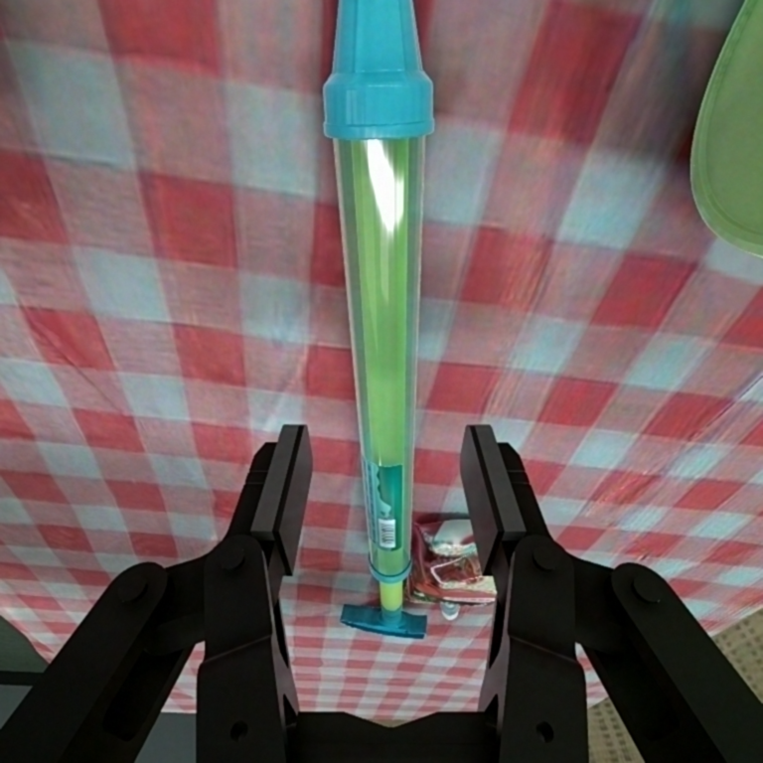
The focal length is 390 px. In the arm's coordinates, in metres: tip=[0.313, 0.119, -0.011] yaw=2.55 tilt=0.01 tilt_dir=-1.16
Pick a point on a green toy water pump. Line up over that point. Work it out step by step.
Green toy water pump: at (373, 75)
Going straight down, the gripper lands at: (386, 376)
Offset right in the picture ≈ -0.003 m
Offset up in the picture ≈ 0.093 m
Picture right, in the arm's axes = (cos(yaw), sin(yaw)) = (cos(2.55), sin(2.55)) = (-0.830, 0.558)
Picture up, in the arm's axes = (-sin(yaw), cos(yaw)) = (-0.558, -0.830)
Move = offset right × picture right + offset up × picture up = -0.003 × (-0.830, 0.558) + 0.093 × (-0.558, -0.830) = (-0.049, -0.079) m
New position = tip + move = (0.313, 0.119) + (-0.049, -0.079) = (0.264, 0.040) m
Distance to move = √((-0.049)² + (-0.079)²) = 0.093 m
Lined up already (within 0.02 m)? 0.093 ≥ 0.02, so no
